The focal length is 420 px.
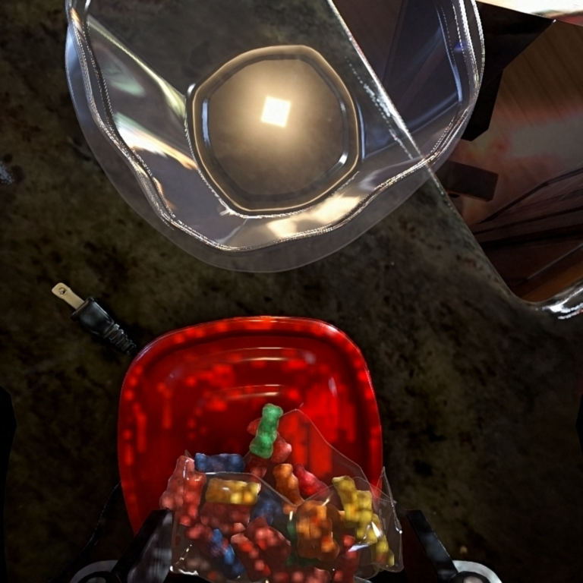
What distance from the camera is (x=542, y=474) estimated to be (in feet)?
0.89

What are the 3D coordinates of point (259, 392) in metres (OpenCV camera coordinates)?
(-0.019, 0.061, 0.257)

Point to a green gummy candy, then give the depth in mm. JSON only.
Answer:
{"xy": [260, 449], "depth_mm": 238}

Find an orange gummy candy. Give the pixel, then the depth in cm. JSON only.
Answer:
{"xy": [284, 479], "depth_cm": 24.0}

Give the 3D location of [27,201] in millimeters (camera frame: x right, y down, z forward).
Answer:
(-164, -56, 262)

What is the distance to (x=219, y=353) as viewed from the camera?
0.26m

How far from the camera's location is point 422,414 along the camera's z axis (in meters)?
0.27

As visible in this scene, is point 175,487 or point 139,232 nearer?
point 175,487

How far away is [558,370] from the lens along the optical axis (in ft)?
0.88

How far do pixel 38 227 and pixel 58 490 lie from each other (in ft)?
0.55

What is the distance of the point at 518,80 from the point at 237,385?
51.65 inches

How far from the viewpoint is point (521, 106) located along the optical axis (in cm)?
118.1

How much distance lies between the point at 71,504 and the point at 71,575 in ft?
0.15

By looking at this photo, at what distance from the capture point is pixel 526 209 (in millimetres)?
852

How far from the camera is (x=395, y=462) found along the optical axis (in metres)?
0.27

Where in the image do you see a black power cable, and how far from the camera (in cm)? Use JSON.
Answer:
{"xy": [99, 326], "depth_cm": 24.8}

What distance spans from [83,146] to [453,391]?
279 millimetres

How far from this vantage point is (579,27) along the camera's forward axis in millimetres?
1180
